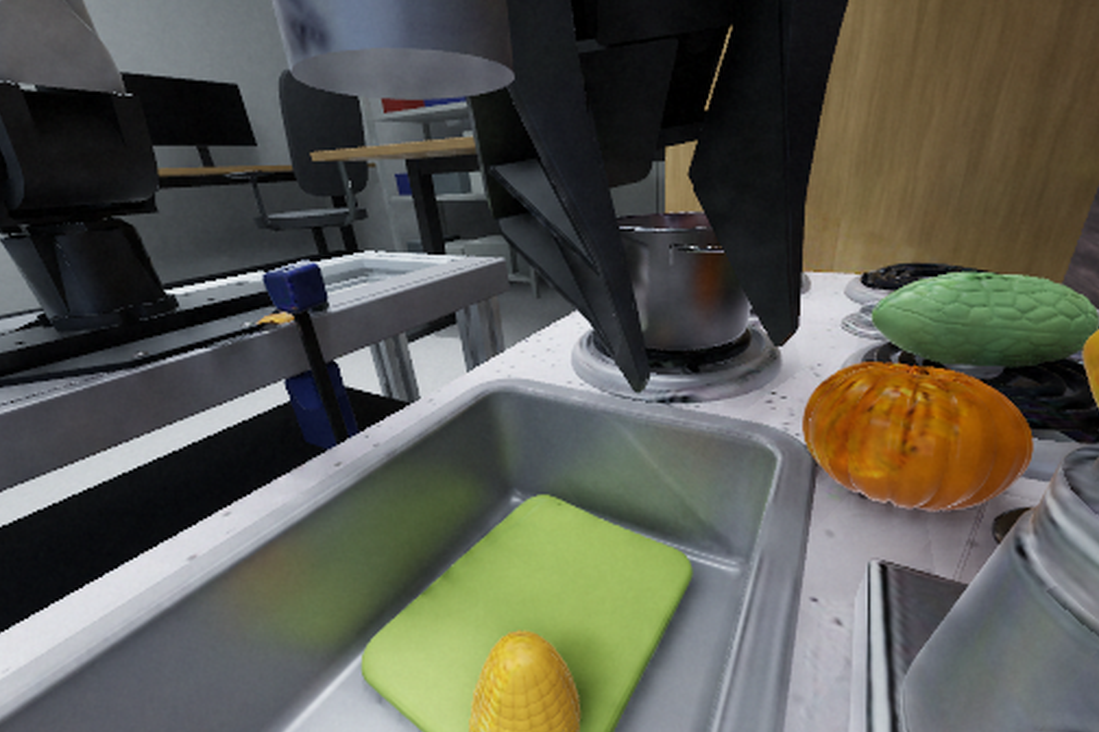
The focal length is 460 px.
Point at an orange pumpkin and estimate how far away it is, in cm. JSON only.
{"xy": [962, 452], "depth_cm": 13.2}
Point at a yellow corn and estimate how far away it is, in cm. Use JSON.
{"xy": [517, 726], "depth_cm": 14.1}
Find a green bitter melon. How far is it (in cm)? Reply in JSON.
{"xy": [1041, 312], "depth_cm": 19.6}
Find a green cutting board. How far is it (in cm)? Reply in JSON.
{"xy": [578, 595], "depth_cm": 20.5}
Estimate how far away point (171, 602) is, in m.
0.14
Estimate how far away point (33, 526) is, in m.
0.37
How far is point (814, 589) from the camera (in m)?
0.14
